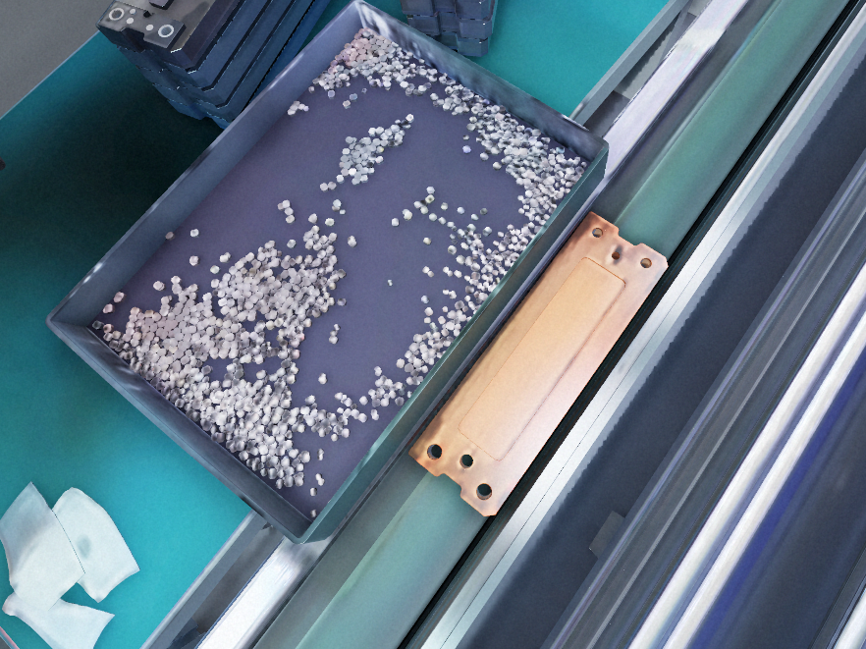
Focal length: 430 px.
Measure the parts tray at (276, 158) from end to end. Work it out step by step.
True size ≈ 27.0 cm
Endpoints: (174, 442), (489, 70)
Apparent size = √((489 − 174)² + (442 − 70)²) = 487 px
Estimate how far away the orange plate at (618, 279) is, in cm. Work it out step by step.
True size ≈ 15.9 cm
Endpoints: (453, 480), (631, 243)
Apparent size = √((631 − 453)² + (480 − 243)²) = 296 px
Depth = focal length × true size / apparent size = 430 × 15.9 / 296 = 23.1 cm
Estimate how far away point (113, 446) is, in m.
0.236
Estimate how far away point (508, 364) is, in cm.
23.0
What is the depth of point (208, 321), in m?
0.240
